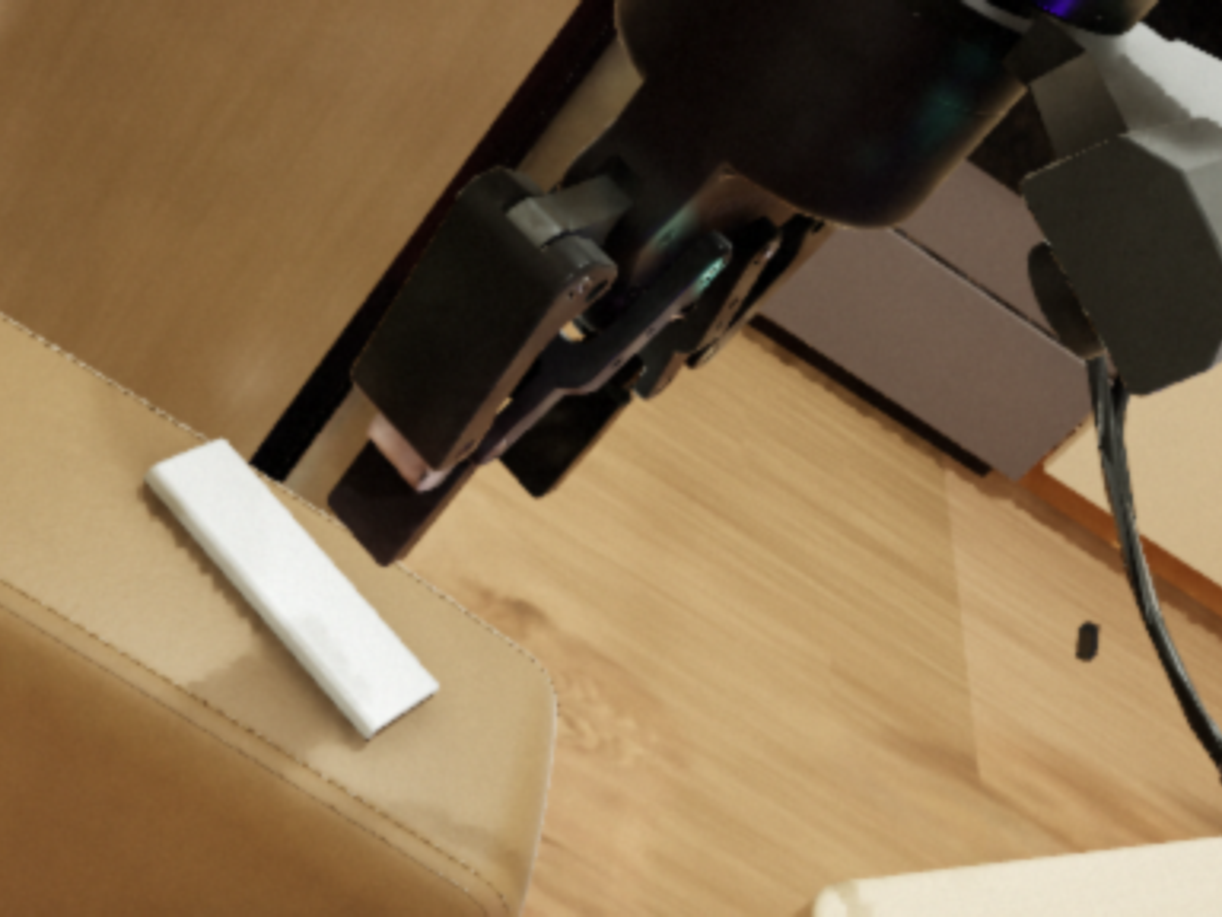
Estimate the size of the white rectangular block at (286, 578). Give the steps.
Physical size: about 9.2 cm
Edge pixels: (181, 455), (404, 715)
Apparent size = sqrt((404 - 181)^2 + (715 - 455)^2) = 343 px
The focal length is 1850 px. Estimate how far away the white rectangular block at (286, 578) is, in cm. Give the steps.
Distance = focal length * physical size / apparent size = 1850 * 9.2 / 343 = 49.6 cm
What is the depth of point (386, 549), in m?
0.41
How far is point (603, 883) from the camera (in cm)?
154.5
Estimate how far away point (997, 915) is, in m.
0.50
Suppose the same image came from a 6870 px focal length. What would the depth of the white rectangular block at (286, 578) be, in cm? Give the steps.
Distance = focal length * physical size / apparent size = 6870 * 9.2 / 343 = 184.3 cm
